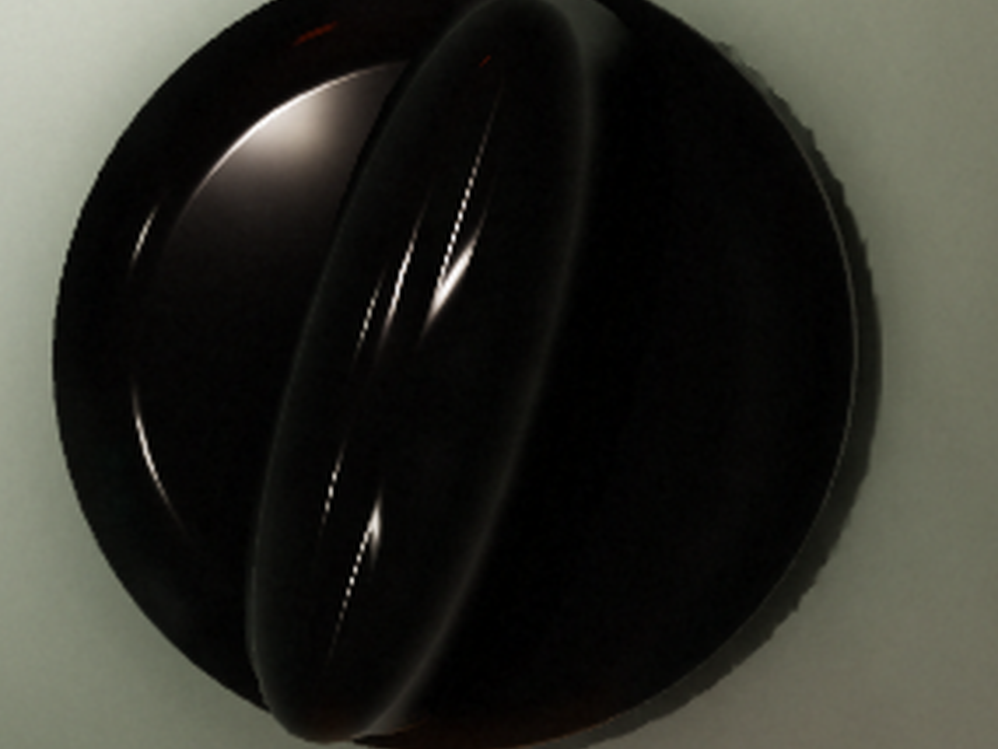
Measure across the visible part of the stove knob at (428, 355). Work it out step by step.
Real size ≈ 4.6 cm
Endpoints: (52, 355), (857, 355)
Size in pixels = 857 - 52 = 805 px
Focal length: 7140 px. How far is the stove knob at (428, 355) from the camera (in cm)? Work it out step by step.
Distance from the camera = focal length × real size / size in pixels = 7140 × 4.6 / 805 = 40.8 cm
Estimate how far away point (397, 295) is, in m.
0.390
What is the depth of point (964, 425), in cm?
41.3
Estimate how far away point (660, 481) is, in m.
0.407
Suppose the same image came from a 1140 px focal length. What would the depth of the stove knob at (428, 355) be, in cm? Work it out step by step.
Distance from the camera = focal length × real size / size in pixels = 1140 × 4.6 / 805 = 6.5 cm
